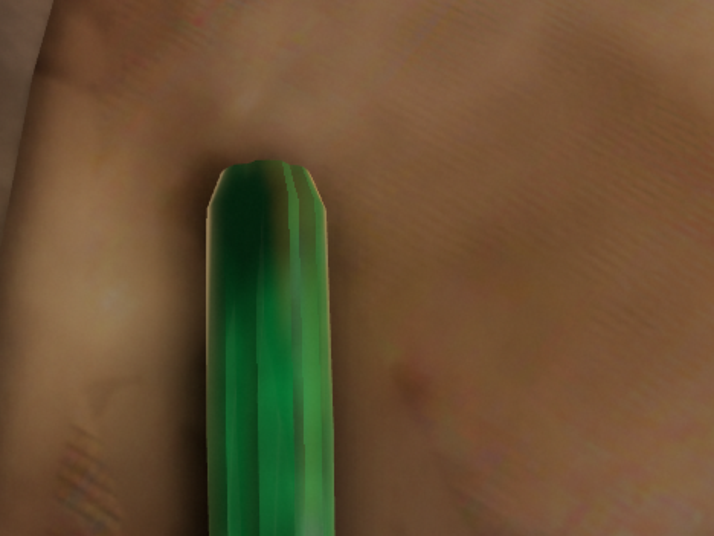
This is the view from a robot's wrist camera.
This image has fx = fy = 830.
Estimate how far from the lens the spot at pixel x=298, y=209 is.
A. 118 millimetres B. 54 millimetres
-> A
Which is farther from the spot the photo was taken from, the spot at pixel x=0, y=60 or the spot at pixel x=286, y=524?
A. the spot at pixel x=286, y=524 B. the spot at pixel x=0, y=60
-> B
the depth at the green handled screwdriver at x=261, y=498?
A. 105 millimetres B. 74 millimetres
-> A
What is the depth value of the spot at pixel x=231, y=393?
A. 219 millimetres B. 109 millimetres C. 438 millimetres
-> B
Camera-to-spot at pixel x=307, y=529 range?
A. 38 millimetres B. 107 millimetres C. 63 millimetres D. 179 millimetres
-> B
